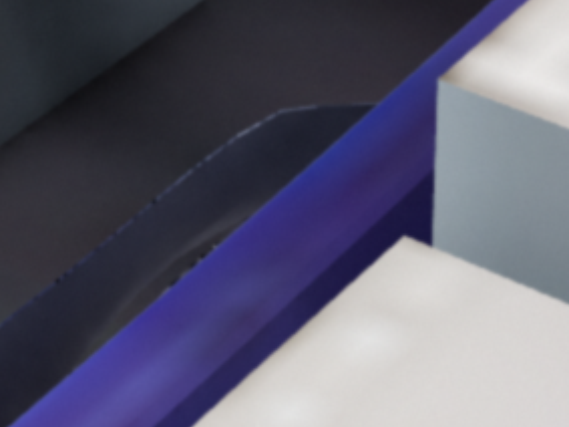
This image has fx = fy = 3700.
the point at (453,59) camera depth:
66.0 cm
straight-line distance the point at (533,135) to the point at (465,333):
5.0 cm
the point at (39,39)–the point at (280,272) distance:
32.4 cm
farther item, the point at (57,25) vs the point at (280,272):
the point at (57,25)
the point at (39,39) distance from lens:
92.2 cm
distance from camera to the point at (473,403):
48.6 cm
